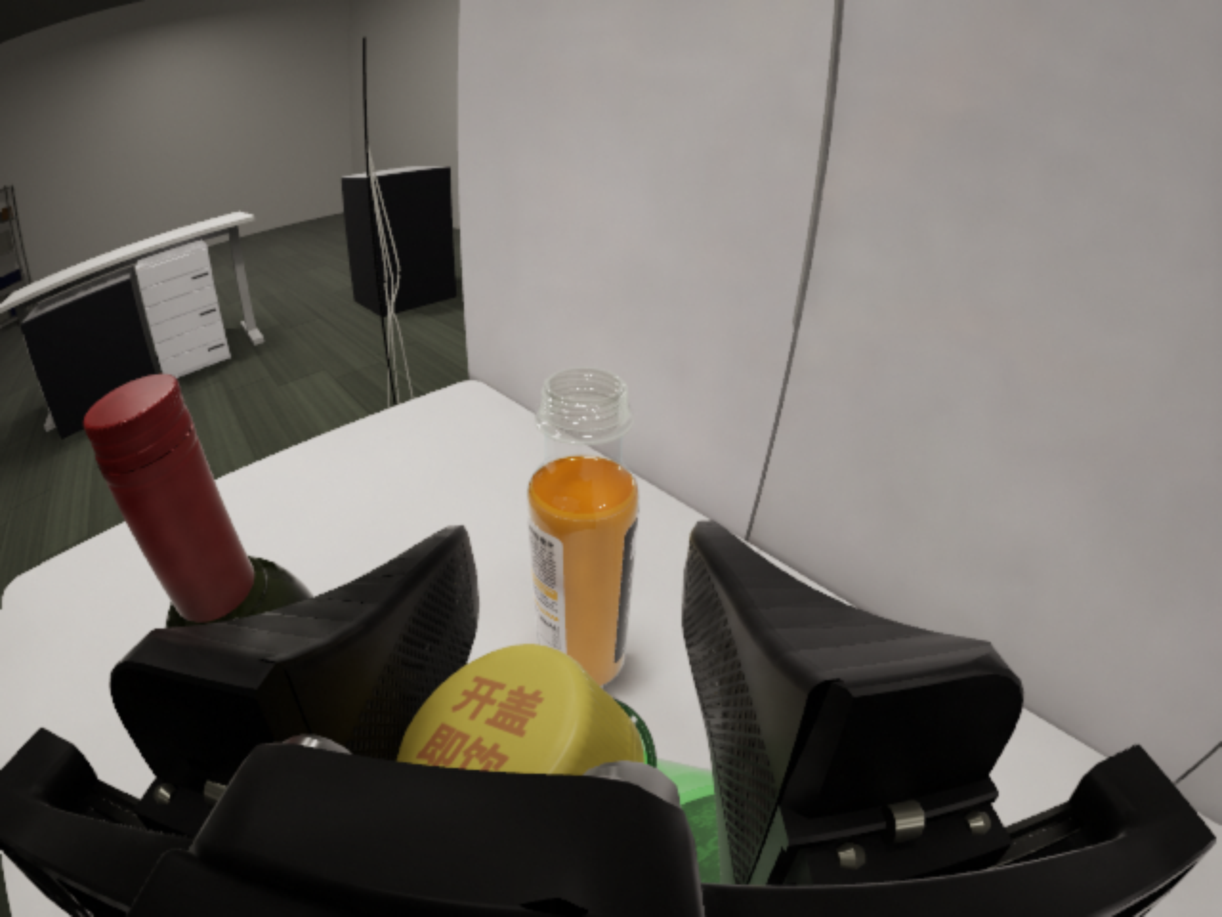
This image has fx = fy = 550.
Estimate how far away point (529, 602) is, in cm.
36.1
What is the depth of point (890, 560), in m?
0.33
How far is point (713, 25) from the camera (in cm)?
26.5
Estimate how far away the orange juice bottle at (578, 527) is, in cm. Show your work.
True span ≈ 5.1 cm
Edges: (526, 527), (637, 527)
Apparent span = 637 - 526 = 111 px
Distance = focal length * true span / apparent span = 550 * 5.1 / 111 = 25.3 cm
